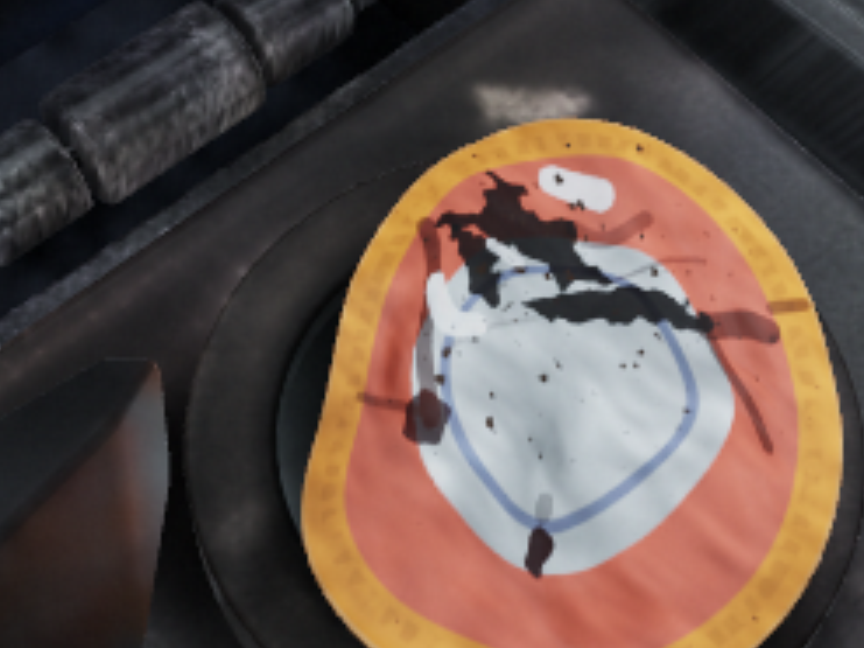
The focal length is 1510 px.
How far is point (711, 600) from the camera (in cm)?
11.6
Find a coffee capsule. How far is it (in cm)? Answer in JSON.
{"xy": [669, 390], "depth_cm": 12.5}
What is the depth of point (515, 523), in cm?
11.9
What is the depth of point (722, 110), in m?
0.156
